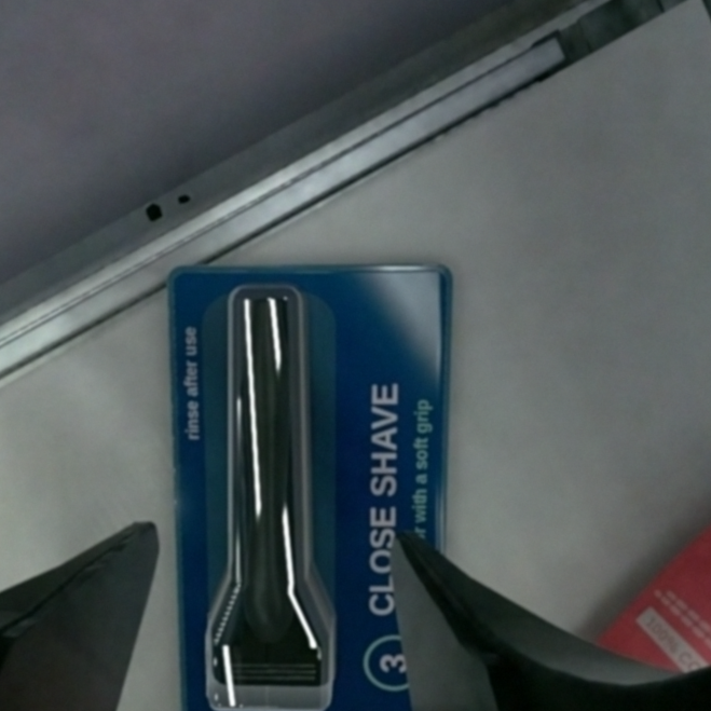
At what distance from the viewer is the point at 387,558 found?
0.666 ft

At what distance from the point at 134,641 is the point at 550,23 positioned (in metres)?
0.296

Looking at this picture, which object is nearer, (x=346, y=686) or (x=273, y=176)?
(x=346, y=686)

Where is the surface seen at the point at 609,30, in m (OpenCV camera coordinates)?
(0.095, -0.124, 0.225)

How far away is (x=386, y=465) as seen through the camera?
201mm

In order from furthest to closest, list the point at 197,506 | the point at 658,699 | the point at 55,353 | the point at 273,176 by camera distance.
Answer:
the point at 273,176 > the point at 55,353 > the point at 197,506 > the point at 658,699

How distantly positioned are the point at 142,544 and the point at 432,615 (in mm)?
72

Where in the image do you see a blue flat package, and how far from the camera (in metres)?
(327, 435), 0.198 metres

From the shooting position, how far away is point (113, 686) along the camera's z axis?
108mm

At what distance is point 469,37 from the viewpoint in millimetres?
244

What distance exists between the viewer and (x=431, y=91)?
10.16 inches

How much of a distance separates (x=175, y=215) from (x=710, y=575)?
9.80 inches

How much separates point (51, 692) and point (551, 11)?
11.70 inches

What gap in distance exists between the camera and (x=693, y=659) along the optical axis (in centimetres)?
18.0

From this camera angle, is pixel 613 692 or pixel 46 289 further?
pixel 46 289

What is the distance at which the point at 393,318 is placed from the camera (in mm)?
198

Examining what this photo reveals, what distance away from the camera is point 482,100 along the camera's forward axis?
221 mm

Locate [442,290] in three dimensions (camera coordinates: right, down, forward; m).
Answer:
(0.030, -0.023, 0.199)
